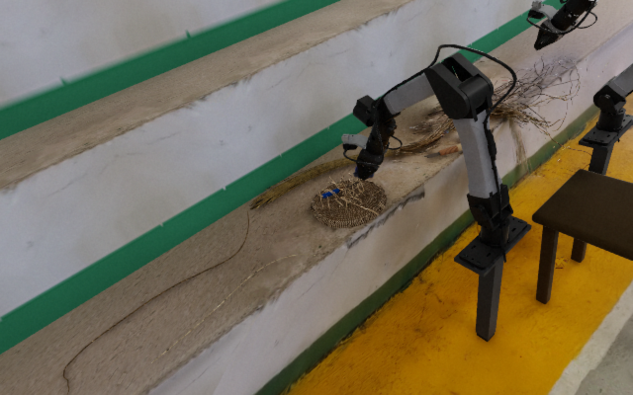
Please give distance of the brown chair at pixel column 588, row 221 from pixel column 612, row 214. Report lengths in cm. Use a full sentence. Answer: A string stretched from the brown chair at pixel column 588, row 221 to pixel column 612, row 214 would measure 6.8 cm.
Would you say pixel column 402, row 33 or the brown chair at pixel column 588, row 221 is farther from the camera? Use a full sentence. Answer: Of the pair pixel column 402, row 33 and the brown chair at pixel column 588, row 221, the one farther out is pixel column 402, row 33.
Could you estimate how far pixel column 624, row 249 is from the camera (cm)? Use a full sentence. Answer: From where the picture was taken, pixel column 624, row 249 is about 93.9 cm away.
As seen in the photo, which lies farther from the camera: pixel column 314, row 110 or pixel column 612, row 214? Use a full sentence. Answer: Between pixel column 612, row 214 and pixel column 314, row 110, the one that lies farther from the camera is pixel column 314, row 110.
What's the camera depth reading for pixel column 56, row 236 (cm)? Use a full sentence. Answer: The estimated depth of pixel column 56, row 236 from the camera is 101.9 cm.
Please verify whether the lens is less than 50 cm from pixel column 555, row 202. Return a boolean. Answer: false
